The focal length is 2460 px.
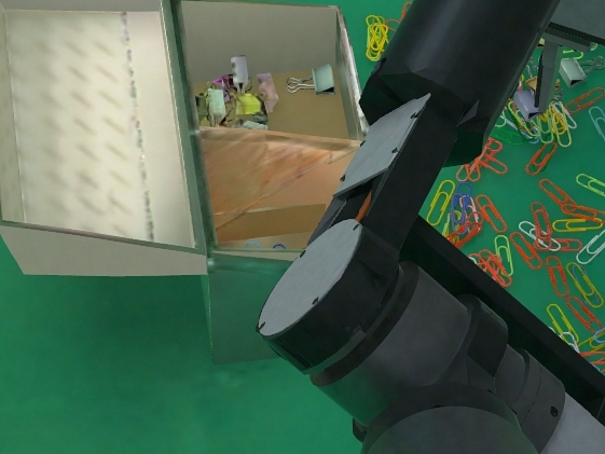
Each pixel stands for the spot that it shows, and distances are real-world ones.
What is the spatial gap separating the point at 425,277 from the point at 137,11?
1.584 ft

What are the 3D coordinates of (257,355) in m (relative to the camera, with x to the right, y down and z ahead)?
(-0.025, 0.070, 1.338)

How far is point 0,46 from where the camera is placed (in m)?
1.31

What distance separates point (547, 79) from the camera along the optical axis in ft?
4.39

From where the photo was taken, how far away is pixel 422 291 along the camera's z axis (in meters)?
0.91

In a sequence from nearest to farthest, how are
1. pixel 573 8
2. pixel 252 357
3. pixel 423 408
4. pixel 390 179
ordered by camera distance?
1. pixel 423 408
2. pixel 390 179
3. pixel 573 8
4. pixel 252 357

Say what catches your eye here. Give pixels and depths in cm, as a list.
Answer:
- mint green binder clip [324,82]: 140.3 cm

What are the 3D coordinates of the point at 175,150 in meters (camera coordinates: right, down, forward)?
(-0.067, -0.041, 1.304)

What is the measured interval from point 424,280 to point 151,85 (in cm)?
44.6

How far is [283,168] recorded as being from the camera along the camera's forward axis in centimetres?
133.3

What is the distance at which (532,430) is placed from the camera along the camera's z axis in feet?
3.00

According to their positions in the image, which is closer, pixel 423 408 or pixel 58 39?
pixel 423 408

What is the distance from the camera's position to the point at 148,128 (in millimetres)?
1310

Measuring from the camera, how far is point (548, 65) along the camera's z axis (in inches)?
52.00

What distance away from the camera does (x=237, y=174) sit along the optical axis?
133.2cm

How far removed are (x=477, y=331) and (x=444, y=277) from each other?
4.6 centimetres

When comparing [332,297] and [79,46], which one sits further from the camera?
[79,46]

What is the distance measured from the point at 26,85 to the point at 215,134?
0.346ft
